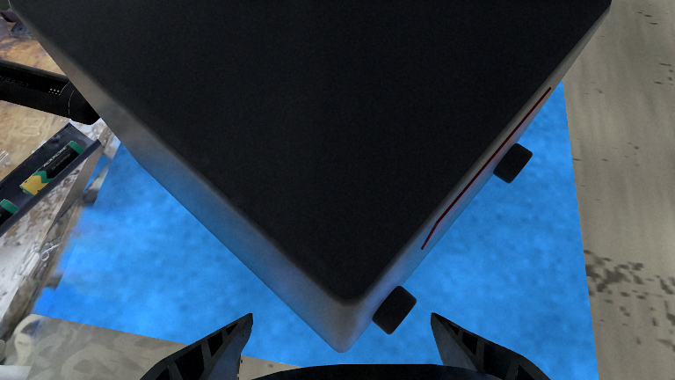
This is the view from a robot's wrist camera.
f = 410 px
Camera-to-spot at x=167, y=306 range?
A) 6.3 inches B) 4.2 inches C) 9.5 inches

C) 9.5 inches

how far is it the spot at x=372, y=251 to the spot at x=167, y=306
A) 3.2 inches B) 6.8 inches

B) 6.8 inches

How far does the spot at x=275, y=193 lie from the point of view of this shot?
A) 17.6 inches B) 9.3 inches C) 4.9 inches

C) 4.9 inches

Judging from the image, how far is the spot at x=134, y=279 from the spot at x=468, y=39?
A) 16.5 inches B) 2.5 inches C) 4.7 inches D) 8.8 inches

D) 8.8 inches

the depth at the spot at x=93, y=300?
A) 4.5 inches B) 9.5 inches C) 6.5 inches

B) 9.5 inches

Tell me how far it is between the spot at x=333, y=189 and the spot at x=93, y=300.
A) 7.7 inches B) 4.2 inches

A) 7.7 inches

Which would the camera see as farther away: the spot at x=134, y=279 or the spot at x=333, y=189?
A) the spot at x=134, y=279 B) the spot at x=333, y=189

A) the spot at x=134, y=279

